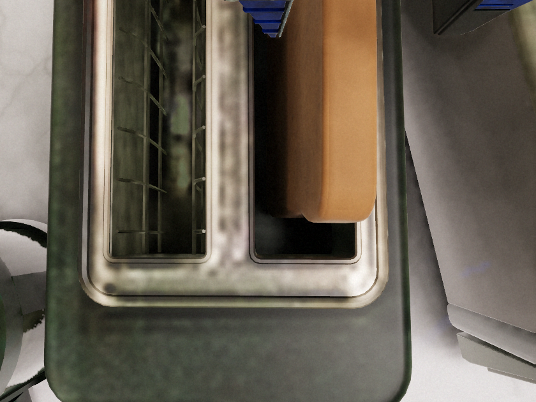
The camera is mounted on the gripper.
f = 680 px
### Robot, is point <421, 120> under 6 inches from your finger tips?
No

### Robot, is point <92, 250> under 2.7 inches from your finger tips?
No

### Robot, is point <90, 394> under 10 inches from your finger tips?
Yes

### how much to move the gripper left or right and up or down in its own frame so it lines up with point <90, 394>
Left 3.2 inches, down 4.5 inches

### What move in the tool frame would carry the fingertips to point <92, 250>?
Left 3.2 inches, down 2.5 inches, forward 2.8 inches

